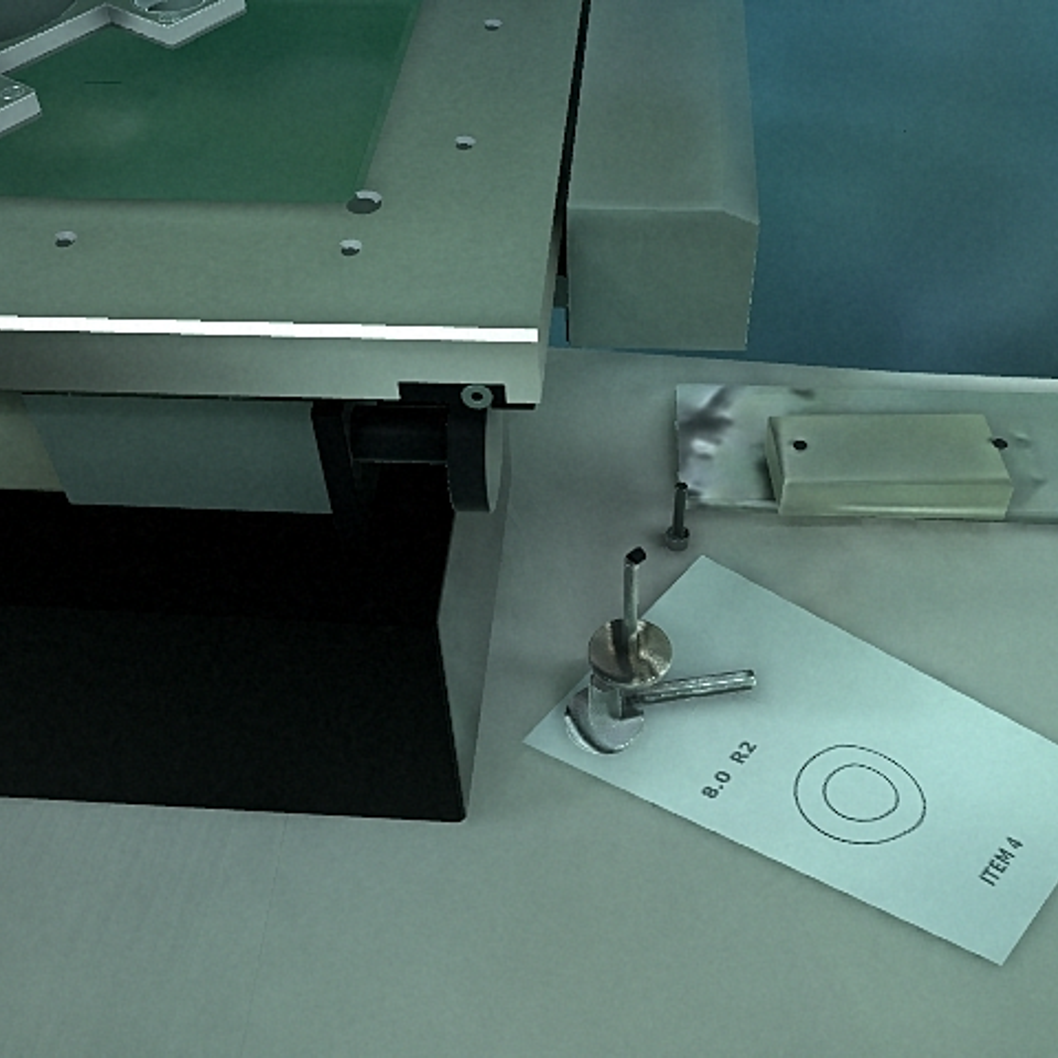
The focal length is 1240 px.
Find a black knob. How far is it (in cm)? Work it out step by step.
Position in the image: (474, 486)
Endpoints: (352, 458), (501, 458)
Size in pixels = 501 - 352 = 149 px
Real size ≈ 4.9 cm
Depth = focal length × real size / size in pixels = 1240 × 4.9 / 149 = 40.8 cm
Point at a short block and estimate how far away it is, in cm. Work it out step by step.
Position in the image: (816, 452)
Endpoints: (769, 467), (1004, 467)
Size in pixels = 1004 - 769 = 235 px
Real size ≈ 11.0 cm
Depth = focal length × real size / size in pixels = 1240 × 11.0 / 235 = 58.0 cm
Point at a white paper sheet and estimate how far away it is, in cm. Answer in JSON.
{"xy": [810, 759], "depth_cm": 51.4}
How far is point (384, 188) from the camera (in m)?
0.375
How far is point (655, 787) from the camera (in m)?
0.506
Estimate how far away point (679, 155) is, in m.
0.384
